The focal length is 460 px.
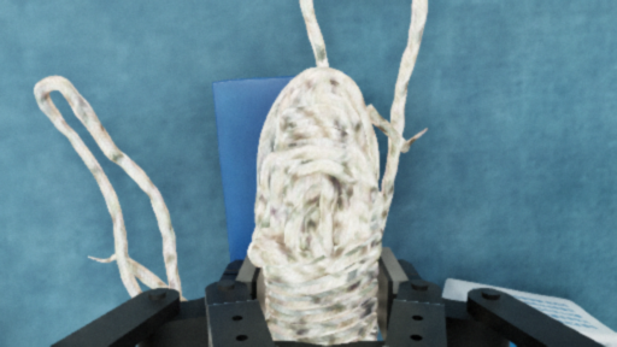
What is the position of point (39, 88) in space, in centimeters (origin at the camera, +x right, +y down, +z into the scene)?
(-9.1, -2.9, 15.4)

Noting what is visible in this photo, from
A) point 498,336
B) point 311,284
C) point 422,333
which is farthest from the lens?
point 311,284

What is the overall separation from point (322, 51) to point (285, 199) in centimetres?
5.6

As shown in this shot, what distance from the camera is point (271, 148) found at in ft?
0.462

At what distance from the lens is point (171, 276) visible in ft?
0.557

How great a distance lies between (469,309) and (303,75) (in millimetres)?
83

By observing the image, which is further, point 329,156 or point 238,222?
point 238,222

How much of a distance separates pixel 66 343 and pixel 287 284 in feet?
0.212

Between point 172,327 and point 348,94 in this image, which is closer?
point 172,327

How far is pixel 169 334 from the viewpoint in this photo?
0.402ft

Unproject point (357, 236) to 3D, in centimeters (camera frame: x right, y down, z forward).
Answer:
(1.6, 2.0, 14.6)

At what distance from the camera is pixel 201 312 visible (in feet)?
0.418

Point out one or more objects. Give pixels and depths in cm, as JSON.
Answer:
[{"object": "beige braided rope", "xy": [304, 174], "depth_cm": 13.6}]

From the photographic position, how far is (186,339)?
0.408 feet

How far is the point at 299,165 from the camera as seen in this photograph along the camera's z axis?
137 millimetres

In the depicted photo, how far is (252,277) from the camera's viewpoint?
14.2 centimetres

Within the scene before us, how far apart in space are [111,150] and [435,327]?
0.405 ft

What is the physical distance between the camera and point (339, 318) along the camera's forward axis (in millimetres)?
149
